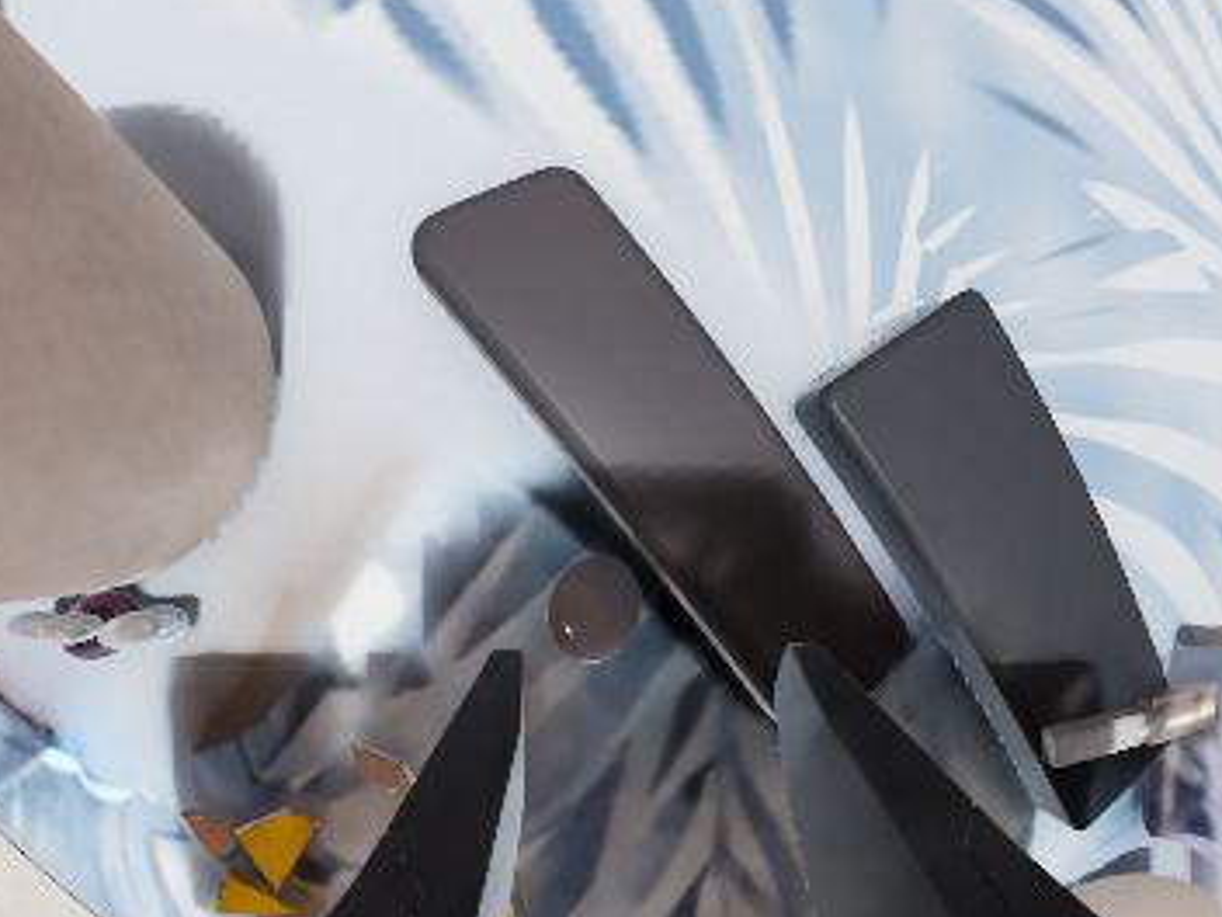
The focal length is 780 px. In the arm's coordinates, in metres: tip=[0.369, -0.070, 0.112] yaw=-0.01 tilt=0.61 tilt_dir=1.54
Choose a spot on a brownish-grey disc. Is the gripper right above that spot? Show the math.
Brownish-grey disc: pixel (578, 599)
Going straight down, the gripper lands at: (611, 623)
Error right in the picture ≈ -0.006 m
Error up in the picture ≈ 0.005 m
Picture right, in the arm's axes = (cos(yaw), sin(yaw)) = (cos(-0.01), sin(-0.01)) = (1.000, -0.010)
Picture up, in the arm's axes = (-sin(yaw), cos(yaw)) = (0.010, 1.000)
Move = error right × picture right + error up × picture up = -0.006 × (1.000, -0.010) + 0.005 × (0.010, 1.000) = (-0.006, 0.005) m
New position = tip + move = (0.369, -0.070) + (-0.006, 0.005) = (0.363, -0.065) m
Distance to move = √((-0.006)² + 0.005²) = 0.008 m
Lined up (within 0.02 m)? 0.008 < 0.02, so yes
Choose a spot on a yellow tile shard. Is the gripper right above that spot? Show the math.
Yellow tile shard: pixel (272, 842)
Going straight down, the gripper lands at: (611, 623)
Error right in the picture ≈ -0.073 m
Error up in the picture ≈ -0.050 m
Picture right, in the arm's axes = (cos(yaw), sin(yaw)) = (cos(-0.01), sin(-0.01)) = (1.000, -0.010)
Picture up, in the arm's axes = (-sin(yaw), cos(yaw)) = (0.010, 1.000)
Move = error right × picture right + error up × picture up = -0.073 × (1.000, -0.010) + (-0.050) × (0.010, 1.000) = (-0.073, -0.049) m
New position = tip + move = (0.369, -0.070) + (-0.073, -0.049) = (0.296, -0.119) m
Distance to move = √((-0.073)² + (-0.049)²) = 0.088 m
Lined up (within 0.02 m)? 0.088 ≥ 0.02, so no
